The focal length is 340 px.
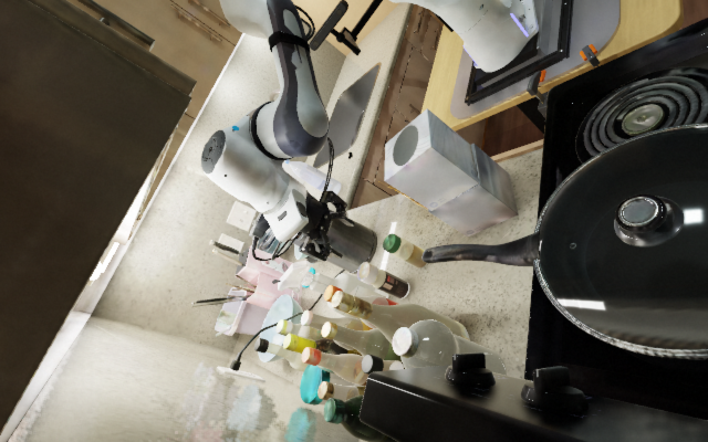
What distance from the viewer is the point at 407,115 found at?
1.638m

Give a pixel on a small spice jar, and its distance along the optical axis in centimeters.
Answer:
(387, 285), 79.4 centimeters

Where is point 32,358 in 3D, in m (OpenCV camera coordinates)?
(-0.196, 0.084, 0.209)

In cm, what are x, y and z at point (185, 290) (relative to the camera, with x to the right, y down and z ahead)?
(-74.6, 30.6, 151.6)

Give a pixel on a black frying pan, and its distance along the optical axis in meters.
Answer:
(491, 253), 0.526 meters

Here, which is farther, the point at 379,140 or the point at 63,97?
the point at 379,140

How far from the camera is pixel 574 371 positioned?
0.446 metres

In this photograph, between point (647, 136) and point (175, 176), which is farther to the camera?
point (175, 176)

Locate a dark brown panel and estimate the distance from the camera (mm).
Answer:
(138,42), 311 mm

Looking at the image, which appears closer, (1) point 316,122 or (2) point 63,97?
(2) point 63,97

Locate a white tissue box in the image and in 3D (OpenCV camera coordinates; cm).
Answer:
(410, 165), at (9.8, -9.6, 59.2)

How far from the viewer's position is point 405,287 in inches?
32.28

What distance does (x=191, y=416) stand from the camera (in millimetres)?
419

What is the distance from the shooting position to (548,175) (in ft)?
1.946

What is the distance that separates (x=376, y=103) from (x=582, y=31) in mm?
821

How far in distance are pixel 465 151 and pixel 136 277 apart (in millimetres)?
1402

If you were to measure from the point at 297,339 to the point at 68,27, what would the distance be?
563 mm

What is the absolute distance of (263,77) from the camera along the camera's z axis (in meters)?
1.905

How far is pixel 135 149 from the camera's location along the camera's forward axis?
25.9cm

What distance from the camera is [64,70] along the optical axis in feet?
0.791

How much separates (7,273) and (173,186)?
4.882 ft
